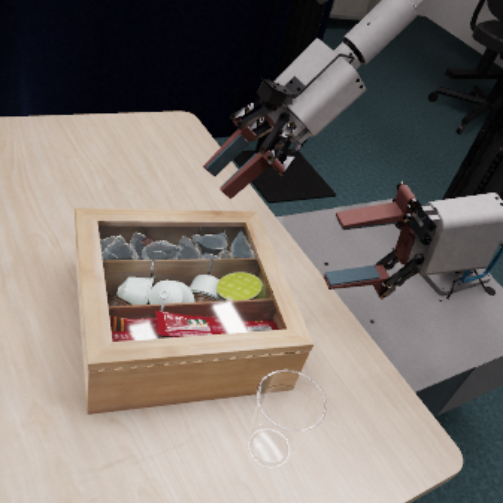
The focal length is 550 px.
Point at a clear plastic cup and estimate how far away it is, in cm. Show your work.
Position in the image: (287, 390)
Edge pixels: (247, 453), (310, 377)
Size in pixels = sqrt((310 - 247)^2 + (453 - 377)^2) = 99 px
Real size: about 10.6 cm
Distance from the camera = focal length * real size / size in pixels = 550 * 10.6 / 99 = 58.9 cm
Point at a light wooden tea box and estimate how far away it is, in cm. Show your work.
Position in the image: (160, 332)
Edge pixels: (79, 311), (292, 295)
Size in pixels = sqrt((292 - 79)^2 + (311 - 295)^2) = 214 px
Real size: about 23.1 cm
Distance from the camera = focal length * real size / size in pixels = 550 * 23.1 / 214 = 59.4 cm
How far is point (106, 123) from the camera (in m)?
0.951
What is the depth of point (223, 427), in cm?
59.1
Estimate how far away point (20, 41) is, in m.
1.581
